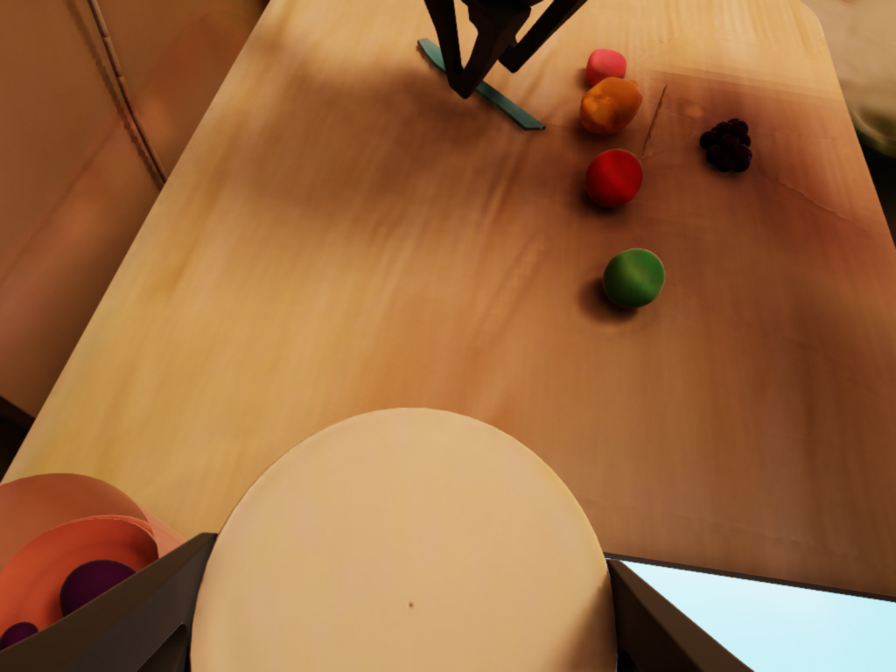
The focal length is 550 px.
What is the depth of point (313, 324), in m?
0.256
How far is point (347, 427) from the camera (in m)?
0.106
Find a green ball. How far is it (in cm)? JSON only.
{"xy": [632, 276], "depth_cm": 25.3}
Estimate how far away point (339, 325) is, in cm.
25.7
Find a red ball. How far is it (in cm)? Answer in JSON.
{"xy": [624, 181], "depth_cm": 28.4}
